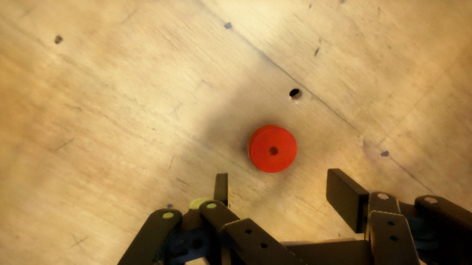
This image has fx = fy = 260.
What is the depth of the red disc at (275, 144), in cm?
19.1
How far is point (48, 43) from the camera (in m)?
0.174
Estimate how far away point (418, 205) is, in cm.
11.5
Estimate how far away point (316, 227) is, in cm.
22.7
